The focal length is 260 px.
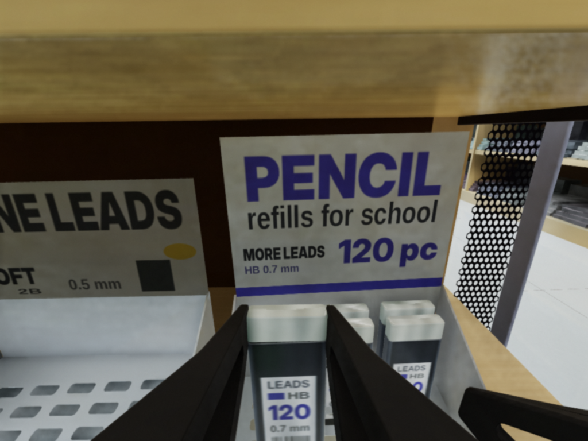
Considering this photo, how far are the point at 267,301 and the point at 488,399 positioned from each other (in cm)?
11.9

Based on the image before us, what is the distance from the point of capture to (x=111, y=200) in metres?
0.172

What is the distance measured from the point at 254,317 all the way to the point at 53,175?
1.296 ft

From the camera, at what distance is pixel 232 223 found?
148 millimetres

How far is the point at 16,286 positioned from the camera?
0.626ft

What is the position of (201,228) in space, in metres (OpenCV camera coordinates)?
(-0.128, 0.011, 0.363)

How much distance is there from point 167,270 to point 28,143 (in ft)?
1.019

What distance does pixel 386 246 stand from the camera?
0.158 m

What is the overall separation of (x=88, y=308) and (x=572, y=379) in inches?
36.93

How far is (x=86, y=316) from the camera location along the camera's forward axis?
199mm

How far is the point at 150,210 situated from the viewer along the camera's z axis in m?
0.174

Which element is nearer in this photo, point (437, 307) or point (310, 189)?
point (310, 189)

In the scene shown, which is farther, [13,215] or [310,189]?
[13,215]

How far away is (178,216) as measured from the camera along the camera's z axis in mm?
175

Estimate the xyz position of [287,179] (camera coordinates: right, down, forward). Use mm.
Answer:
(-3, -22, 142)

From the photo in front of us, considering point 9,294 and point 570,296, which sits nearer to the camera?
point 9,294

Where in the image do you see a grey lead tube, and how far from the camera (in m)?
(298, 403), 0.114 m

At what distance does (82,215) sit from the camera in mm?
175
